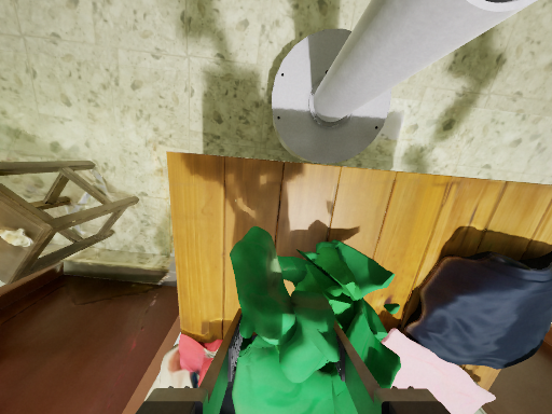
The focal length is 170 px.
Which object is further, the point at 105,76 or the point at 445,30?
the point at 105,76

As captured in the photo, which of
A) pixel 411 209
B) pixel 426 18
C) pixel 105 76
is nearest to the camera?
pixel 426 18

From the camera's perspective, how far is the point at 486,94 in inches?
39.32

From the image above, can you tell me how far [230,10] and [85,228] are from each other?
156.2 centimetres

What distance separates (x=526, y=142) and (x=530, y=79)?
35.1cm

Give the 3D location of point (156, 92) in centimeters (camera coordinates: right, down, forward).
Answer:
(-66.8, -64.3, 97.9)

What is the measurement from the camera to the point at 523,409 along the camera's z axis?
2.357ft

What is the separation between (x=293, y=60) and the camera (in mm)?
704

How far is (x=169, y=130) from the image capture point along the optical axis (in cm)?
102.8

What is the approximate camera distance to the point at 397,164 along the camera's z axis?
1.09m

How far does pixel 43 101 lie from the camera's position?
0.98 meters

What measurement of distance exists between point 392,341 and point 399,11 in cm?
55.2

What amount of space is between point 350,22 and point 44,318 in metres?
2.15

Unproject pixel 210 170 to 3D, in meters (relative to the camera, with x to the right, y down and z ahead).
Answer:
(-0.112, -0.062, 0.300)

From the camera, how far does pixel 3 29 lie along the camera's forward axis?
2.958 feet

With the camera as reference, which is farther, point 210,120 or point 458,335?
point 210,120

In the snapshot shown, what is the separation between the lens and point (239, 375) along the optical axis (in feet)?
0.54
